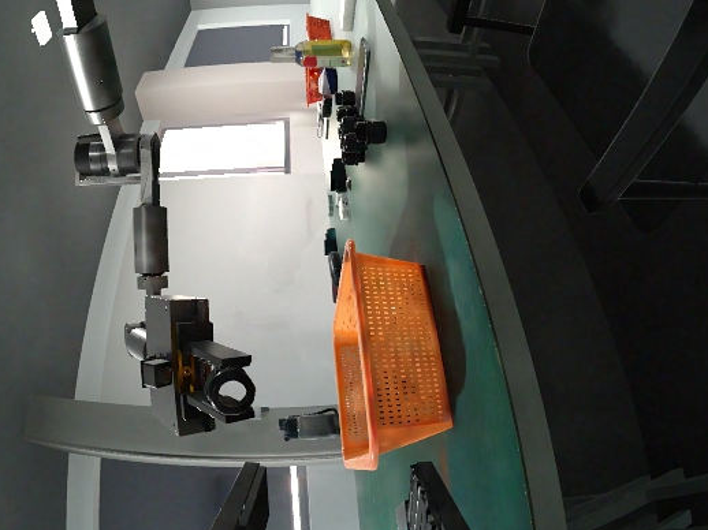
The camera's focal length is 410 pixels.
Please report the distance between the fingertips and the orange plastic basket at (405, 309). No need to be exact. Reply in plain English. approx 0.30 meters
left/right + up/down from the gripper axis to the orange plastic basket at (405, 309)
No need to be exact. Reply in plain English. Move the gripper 0.08 meters right and 0.05 meters up.
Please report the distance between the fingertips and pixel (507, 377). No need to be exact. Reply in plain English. approx 0.19 meters
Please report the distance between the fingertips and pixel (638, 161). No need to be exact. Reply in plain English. approx 0.34 meters
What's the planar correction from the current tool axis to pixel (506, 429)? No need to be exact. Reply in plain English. Aligning the claw with pixel (506, 429) in gripper coordinates takes 0.13 meters right and 0.03 meters down.
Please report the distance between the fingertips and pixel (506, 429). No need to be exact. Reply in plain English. approx 0.18 meters
